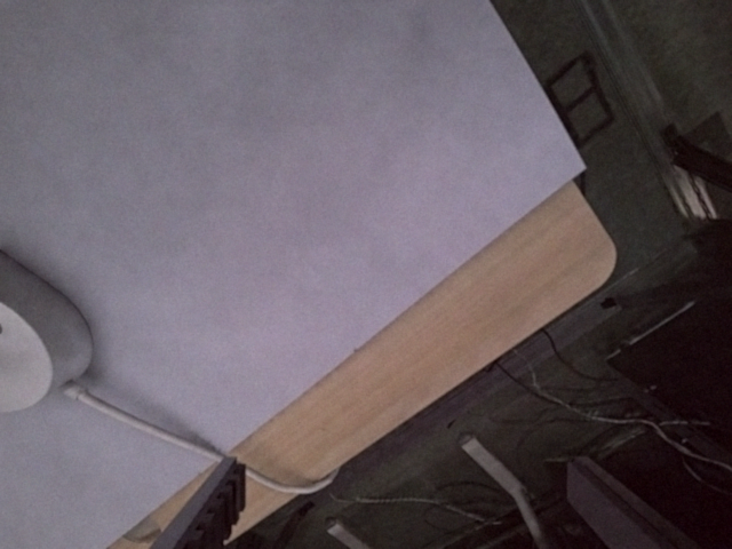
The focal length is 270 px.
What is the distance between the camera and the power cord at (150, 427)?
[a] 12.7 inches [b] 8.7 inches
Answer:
[b]
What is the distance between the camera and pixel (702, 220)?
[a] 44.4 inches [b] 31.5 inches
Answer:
[b]
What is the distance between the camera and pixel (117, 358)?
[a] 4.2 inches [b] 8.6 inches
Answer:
[b]
